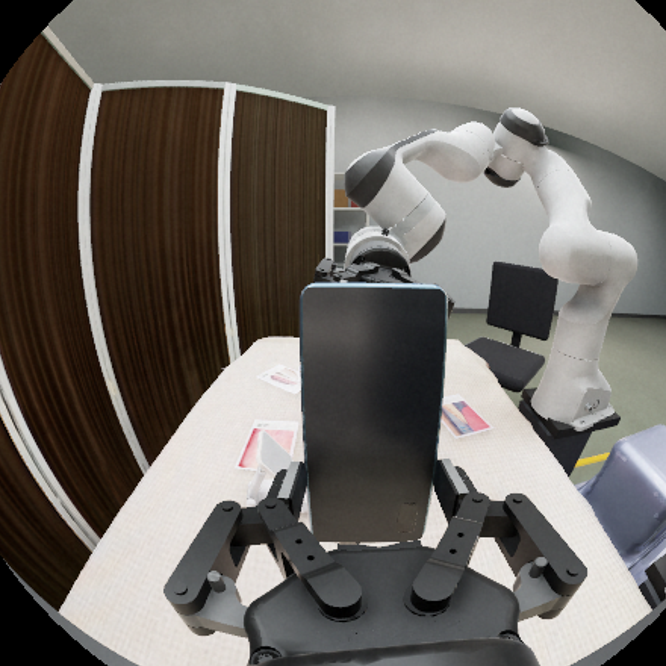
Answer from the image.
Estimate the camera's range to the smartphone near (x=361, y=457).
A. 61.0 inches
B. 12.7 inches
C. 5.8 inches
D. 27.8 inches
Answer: C
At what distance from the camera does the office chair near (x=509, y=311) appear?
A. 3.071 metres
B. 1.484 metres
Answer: B
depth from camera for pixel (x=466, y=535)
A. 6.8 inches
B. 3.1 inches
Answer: B
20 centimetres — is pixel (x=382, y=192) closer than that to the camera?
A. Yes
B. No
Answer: B
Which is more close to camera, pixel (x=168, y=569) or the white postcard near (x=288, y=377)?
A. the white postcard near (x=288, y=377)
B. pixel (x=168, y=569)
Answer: B
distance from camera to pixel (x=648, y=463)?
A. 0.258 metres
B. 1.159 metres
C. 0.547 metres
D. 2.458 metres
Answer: A
